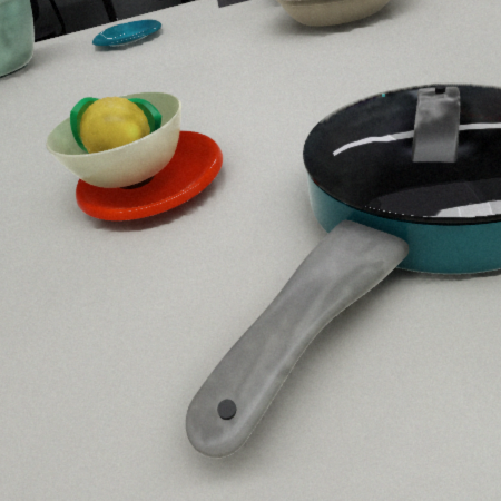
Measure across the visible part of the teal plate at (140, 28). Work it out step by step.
Real size ≈ 9.8 cm
Opposite edges: (92, 41), (161, 24)
Apparent size = √((161 - 92)² + (41 - 24)²) = 71 px
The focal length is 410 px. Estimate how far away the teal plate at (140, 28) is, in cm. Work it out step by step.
Depth = focal length × real size / apparent size = 410 × 9.8 / 71 = 56.6 cm
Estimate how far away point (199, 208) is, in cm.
22.9
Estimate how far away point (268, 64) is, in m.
0.38
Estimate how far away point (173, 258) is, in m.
0.20
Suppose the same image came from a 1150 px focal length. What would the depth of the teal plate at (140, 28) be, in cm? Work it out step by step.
Depth = focal length × real size / apparent size = 1150 × 9.8 / 71 = 158.7 cm
